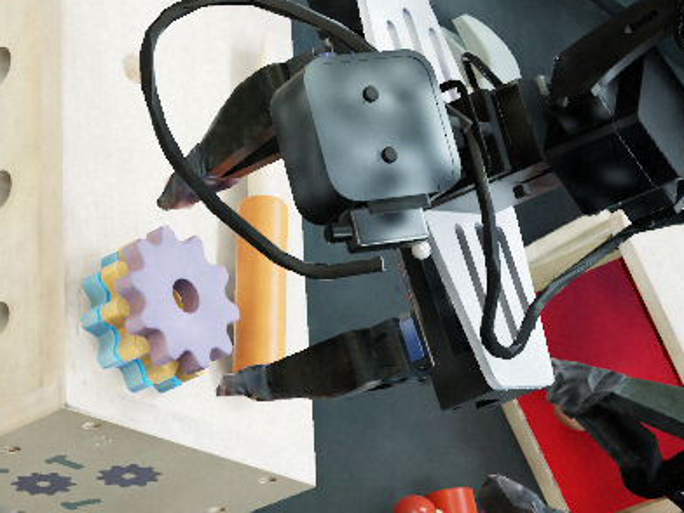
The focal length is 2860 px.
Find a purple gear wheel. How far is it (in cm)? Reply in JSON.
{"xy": [203, 332], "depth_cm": 103.1}
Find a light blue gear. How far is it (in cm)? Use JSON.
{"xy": [96, 299], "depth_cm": 103.5}
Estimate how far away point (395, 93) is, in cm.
88.5
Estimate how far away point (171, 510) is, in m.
1.10
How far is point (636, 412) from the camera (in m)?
1.14
